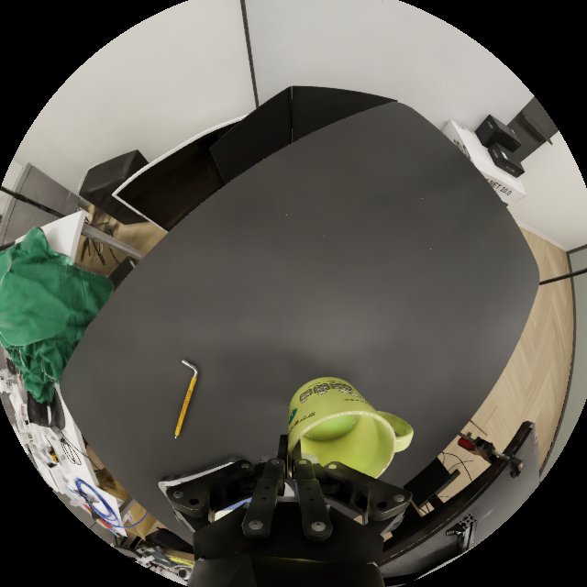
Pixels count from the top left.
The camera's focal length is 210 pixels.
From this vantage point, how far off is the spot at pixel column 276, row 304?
Around 32.4 centimetres.
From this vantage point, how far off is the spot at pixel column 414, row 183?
Around 35.5 centimetres.
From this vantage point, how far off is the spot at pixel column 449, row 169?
Around 36.6 centimetres.
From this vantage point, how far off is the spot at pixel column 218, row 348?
Around 31.4 centimetres.
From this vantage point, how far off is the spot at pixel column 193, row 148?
Around 63.1 centimetres.
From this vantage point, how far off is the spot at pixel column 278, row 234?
Around 33.7 centimetres.
